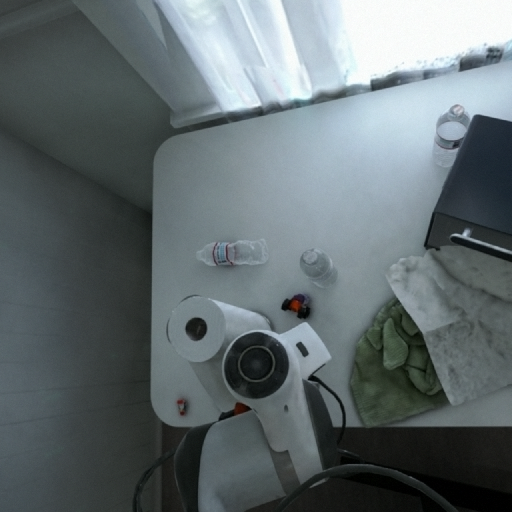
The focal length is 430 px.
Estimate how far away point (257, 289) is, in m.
1.060
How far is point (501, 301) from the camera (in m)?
0.877
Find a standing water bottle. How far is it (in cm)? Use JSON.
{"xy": [328, 274], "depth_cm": 89.3}
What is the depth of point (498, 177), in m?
0.748
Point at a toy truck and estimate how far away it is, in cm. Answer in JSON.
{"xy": [290, 305], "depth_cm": 96.9}
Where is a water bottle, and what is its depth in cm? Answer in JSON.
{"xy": [254, 253], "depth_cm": 102.6}
